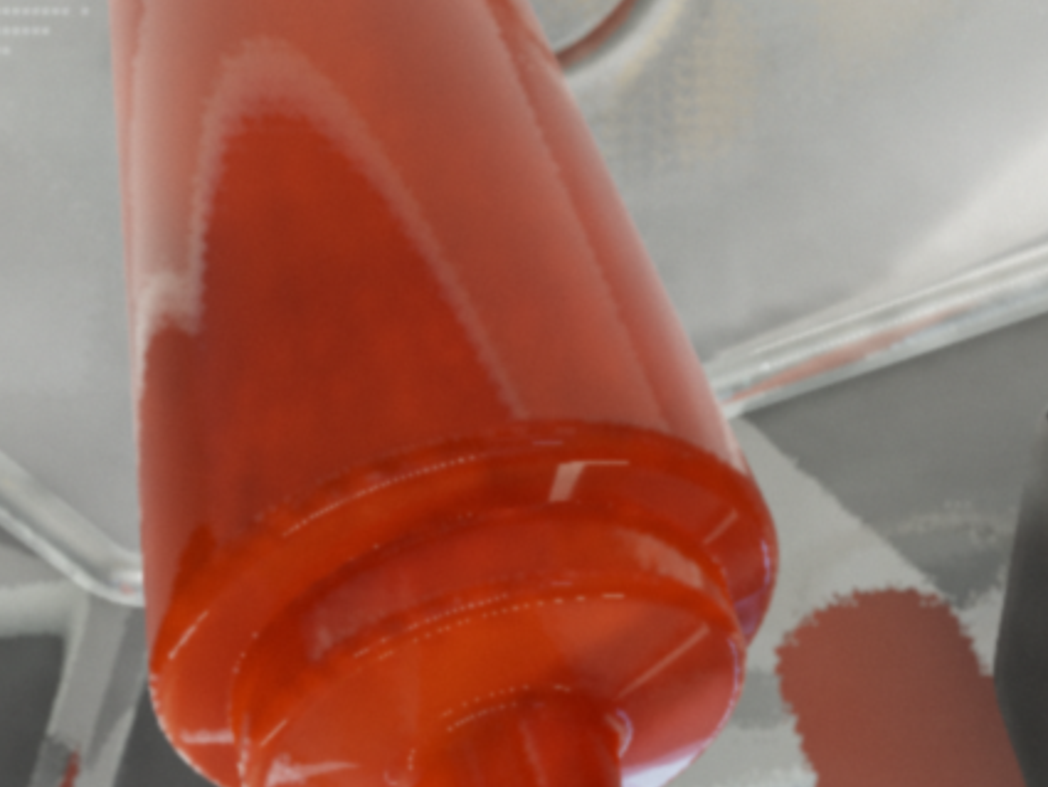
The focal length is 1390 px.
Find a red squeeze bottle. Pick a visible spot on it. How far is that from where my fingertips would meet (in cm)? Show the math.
Where the fingertips would meet: at (476, 440), depth ≈ 8.4 cm
Red squeeze bottle: at (395, 388), depth ≈ 6.6 cm
Ahead = object depth - fingertip depth = 6.6 - 8.4 = -1.8 cm
Right of the fingertips ≈ -0.2 cm
Down from the fingertips ≈ -0.4 cm
Straight-line distance = sqrt(ahead^2 + right^2 + down^2) = sqrt((-1.8)^2 + (-0.2)^2 + (-0.4)^2) = 1.9 cm
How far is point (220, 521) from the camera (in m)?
0.07
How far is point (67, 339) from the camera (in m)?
0.18
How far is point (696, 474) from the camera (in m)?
0.07
